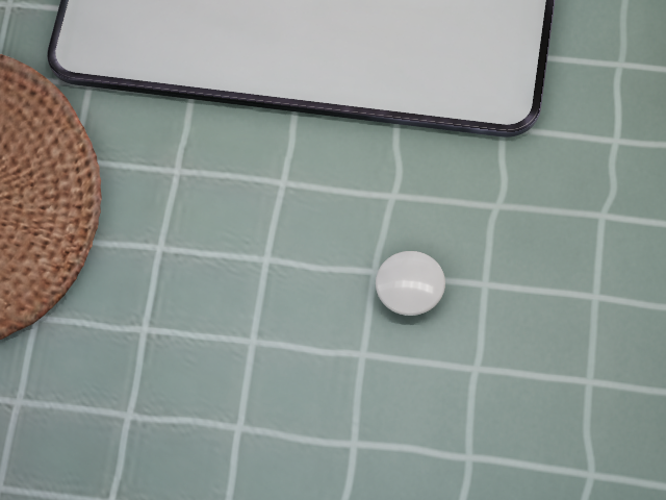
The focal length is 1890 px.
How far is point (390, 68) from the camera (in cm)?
84.8
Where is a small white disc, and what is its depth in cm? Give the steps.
Pixel: (407, 283)
Edge pixels: (375, 283), (445, 283)
Apparent span = 445 - 375 = 70 px
Actual span ≈ 2.9 cm
Distance = focal length × actual span / apparent span = 1890 × 2.9 / 70 = 78.3 cm
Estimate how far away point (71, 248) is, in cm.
81.7
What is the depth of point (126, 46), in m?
0.858
